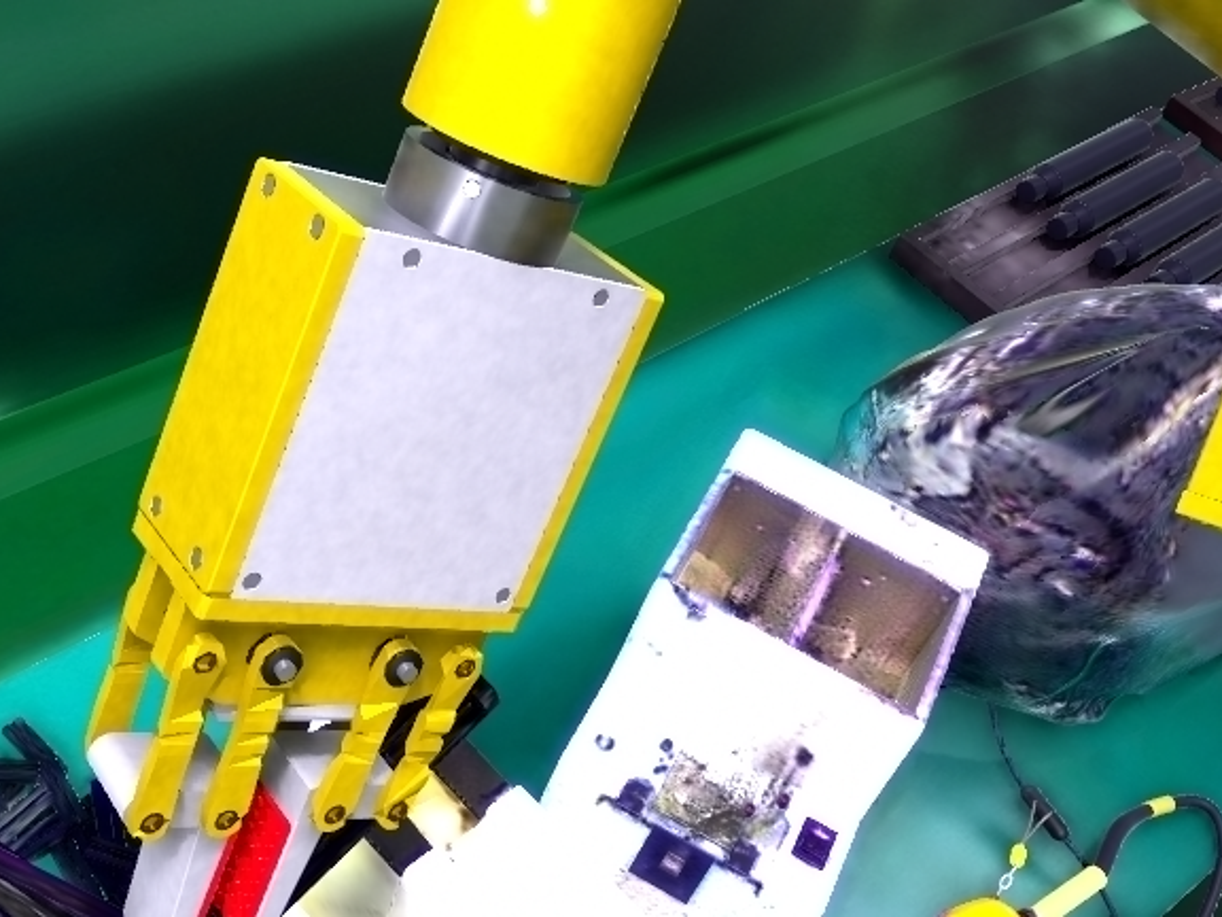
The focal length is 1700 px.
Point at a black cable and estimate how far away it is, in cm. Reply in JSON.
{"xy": [1104, 858], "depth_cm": 80.3}
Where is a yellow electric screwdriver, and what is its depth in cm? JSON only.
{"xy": [1017, 860], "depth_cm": 78.7}
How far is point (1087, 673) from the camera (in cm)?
85.8
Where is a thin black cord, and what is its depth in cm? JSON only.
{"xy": [1042, 805], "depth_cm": 83.9}
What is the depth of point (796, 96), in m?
1.250
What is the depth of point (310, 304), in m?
0.343
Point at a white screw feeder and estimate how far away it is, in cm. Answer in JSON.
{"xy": [794, 673], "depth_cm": 68.2}
